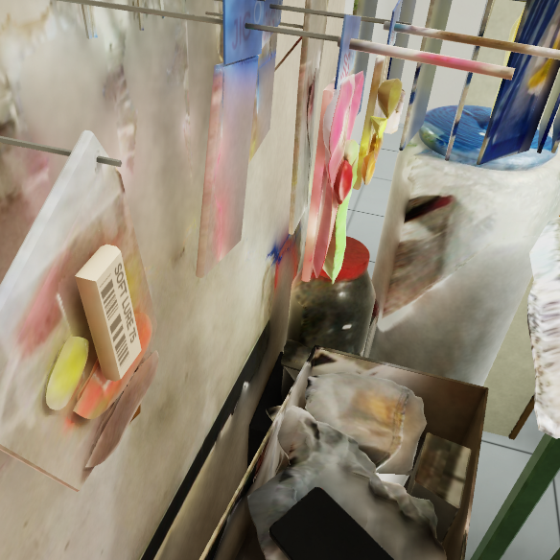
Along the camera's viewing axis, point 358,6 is 0.405 meters out.
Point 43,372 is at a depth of 0.175 meters.
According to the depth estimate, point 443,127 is 0.733 meters from the camera.
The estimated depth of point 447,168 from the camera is 0.701 meters.
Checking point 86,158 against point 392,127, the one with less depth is point 86,158.
